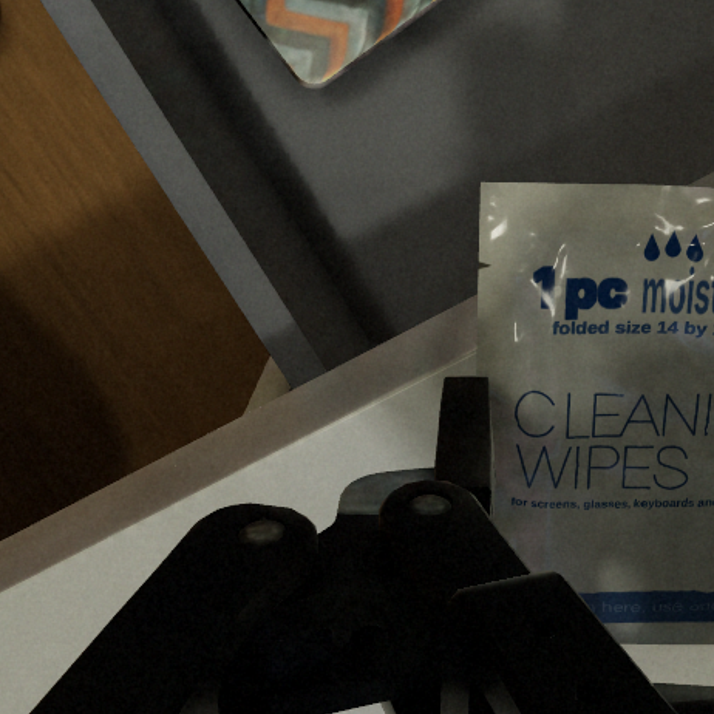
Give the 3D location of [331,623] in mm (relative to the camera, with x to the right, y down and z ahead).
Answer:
(-2, 29, 118)

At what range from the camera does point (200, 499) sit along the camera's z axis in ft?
0.76

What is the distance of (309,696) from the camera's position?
0.12 metres

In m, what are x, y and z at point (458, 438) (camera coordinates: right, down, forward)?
(0.014, 0.011, 0.143)

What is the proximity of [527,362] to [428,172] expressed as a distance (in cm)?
19.4

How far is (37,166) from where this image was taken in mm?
981

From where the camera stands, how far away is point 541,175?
1.114 feet

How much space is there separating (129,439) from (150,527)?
2.836 feet

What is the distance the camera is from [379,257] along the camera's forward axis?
0.36 metres

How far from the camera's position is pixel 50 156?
3.204 ft

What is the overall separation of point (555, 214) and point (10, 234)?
3.052ft

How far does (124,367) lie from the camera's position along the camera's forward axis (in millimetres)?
1049

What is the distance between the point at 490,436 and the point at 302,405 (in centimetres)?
10.2

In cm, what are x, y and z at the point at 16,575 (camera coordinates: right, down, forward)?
(-7.3, 4.7, 24.6)

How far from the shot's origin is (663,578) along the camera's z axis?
17.0cm

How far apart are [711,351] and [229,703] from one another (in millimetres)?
84

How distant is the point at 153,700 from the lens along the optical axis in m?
0.10
